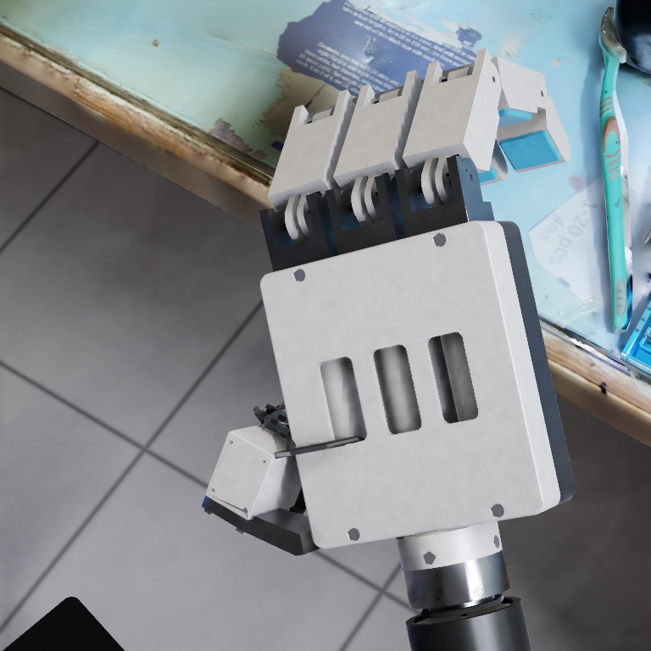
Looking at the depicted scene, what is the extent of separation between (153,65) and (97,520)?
90.3cm

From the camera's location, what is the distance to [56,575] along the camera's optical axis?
1658mm

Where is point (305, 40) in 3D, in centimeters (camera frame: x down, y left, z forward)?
(-15.1, 1.1, 86.4)

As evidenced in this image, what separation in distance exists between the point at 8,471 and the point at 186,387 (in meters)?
0.208

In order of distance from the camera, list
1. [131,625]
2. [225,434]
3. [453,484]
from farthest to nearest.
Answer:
[225,434] > [131,625] > [453,484]

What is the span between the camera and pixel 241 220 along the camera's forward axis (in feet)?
6.149

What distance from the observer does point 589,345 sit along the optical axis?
2.477ft

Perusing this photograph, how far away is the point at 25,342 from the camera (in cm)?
181.0

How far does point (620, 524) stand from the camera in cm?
163.9

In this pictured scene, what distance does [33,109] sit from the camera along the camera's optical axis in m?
1.986

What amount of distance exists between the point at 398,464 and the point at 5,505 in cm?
113.6

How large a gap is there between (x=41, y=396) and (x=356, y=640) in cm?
44.5

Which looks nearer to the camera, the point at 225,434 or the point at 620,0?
the point at 620,0

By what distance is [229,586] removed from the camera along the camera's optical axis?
64.44 inches

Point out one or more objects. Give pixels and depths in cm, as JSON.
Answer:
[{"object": "green toothbrush", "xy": [609, 138], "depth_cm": 79.7}]

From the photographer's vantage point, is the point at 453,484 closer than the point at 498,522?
Yes

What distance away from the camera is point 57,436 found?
174.3 centimetres

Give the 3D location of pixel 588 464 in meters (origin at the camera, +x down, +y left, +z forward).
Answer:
(0.143, -0.270, 1.677)
